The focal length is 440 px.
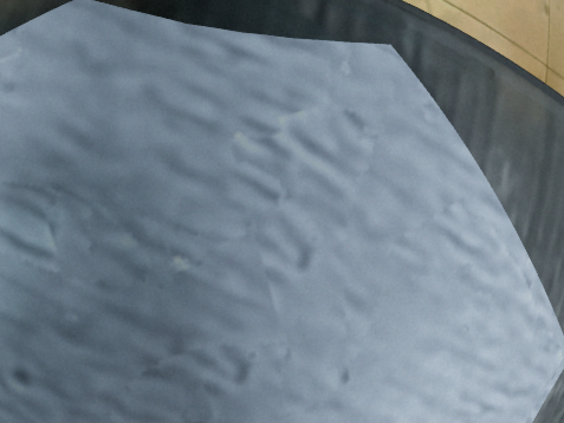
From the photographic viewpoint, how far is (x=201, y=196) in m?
0.058

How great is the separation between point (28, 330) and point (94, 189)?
0.023 m

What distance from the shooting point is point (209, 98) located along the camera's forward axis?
5.8 centimetres

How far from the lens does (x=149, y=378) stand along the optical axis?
0.058 metres

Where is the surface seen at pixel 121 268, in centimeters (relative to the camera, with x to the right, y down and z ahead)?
(-2.1, 0.8, 5.6)

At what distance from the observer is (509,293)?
72mm

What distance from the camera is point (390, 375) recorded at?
67mm

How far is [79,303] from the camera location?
55 millimetres

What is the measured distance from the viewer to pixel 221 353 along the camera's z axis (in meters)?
0.060

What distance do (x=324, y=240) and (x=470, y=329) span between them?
32 millimetres

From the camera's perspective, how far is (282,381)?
0.062m

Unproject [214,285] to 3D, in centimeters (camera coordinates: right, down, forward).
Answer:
(-0.9, 1.0, 5.9)

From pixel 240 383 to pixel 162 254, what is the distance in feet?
0.073

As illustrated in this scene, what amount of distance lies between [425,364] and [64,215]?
0.060 metres

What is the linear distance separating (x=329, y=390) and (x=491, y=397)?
0.035 metres

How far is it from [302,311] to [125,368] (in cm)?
2.7

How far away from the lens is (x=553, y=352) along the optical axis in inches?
3.01

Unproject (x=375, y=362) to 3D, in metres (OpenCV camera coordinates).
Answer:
(0.015, 0.023, 0.066)
